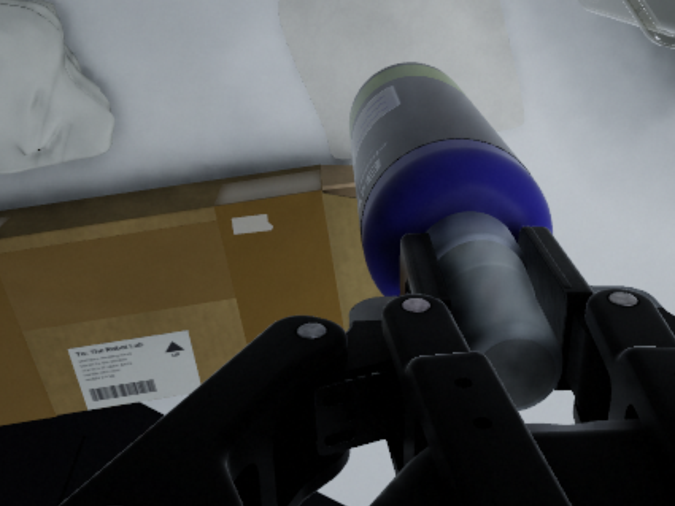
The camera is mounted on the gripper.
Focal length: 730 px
the spray bottle at 424,146 range from camera:
187 mm.
the spot at 628,486 depth from viewpoint:
89 mm.
the spot at 505,314 range from camera:
133 mm.
